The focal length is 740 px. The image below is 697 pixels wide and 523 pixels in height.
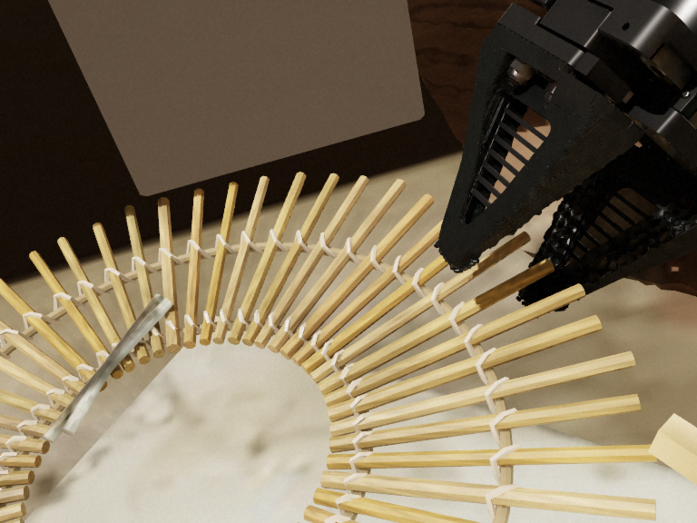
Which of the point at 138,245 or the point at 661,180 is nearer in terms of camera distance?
the point at 661,180

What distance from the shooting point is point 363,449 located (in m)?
0.26

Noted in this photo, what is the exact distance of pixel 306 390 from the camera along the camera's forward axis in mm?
290

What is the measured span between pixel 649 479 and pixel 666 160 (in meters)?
0.12

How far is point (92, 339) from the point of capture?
1.053ft

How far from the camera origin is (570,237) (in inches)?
11.57

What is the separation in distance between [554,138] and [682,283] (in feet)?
0.37

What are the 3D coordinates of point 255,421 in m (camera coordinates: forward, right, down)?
(0.284, -0.036, 0.061)

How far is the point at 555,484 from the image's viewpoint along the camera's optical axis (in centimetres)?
23.9

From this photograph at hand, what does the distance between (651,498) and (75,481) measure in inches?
7.98

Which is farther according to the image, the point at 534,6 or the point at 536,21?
the point at 534,6

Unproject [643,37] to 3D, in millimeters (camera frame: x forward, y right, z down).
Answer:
(206, 82, -62)

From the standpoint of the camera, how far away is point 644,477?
9.22 inches

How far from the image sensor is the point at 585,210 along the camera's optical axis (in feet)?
0.96

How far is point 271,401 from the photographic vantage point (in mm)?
290

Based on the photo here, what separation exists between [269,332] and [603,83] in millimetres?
159

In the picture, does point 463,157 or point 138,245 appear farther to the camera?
point 138,245
